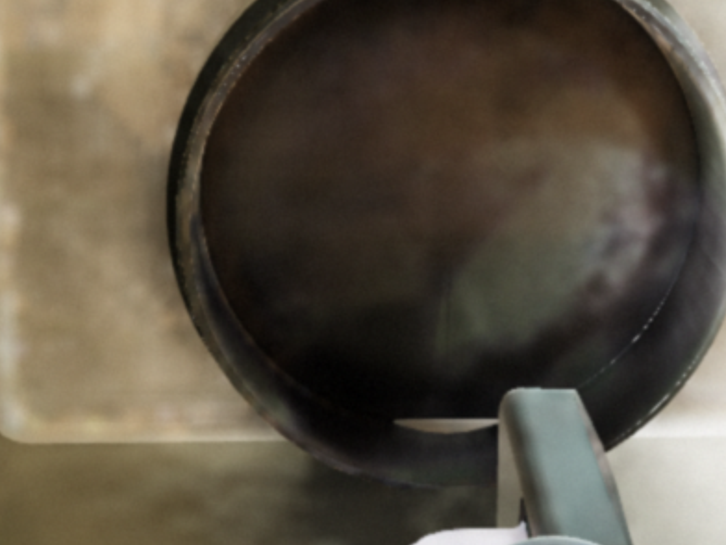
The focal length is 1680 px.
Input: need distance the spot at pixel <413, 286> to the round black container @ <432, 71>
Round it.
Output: about 4 cm
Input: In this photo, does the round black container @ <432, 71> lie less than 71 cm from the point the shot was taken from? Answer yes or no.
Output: yes
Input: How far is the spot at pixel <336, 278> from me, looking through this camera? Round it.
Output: about 29 cm
